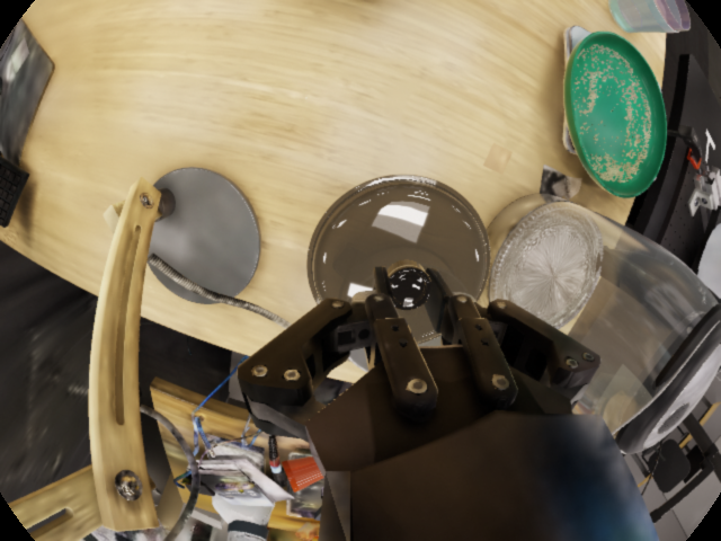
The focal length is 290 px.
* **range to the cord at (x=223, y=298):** 23 centimeters
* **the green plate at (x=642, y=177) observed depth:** 22 centimeters
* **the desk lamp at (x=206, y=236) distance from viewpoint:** 26 centimeters
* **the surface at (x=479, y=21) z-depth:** 19 centimeters
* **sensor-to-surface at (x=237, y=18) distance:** 18 centimeters
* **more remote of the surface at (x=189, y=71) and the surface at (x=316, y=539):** the surface at (x=316, y=539)
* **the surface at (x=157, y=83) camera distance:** 20 centimeters
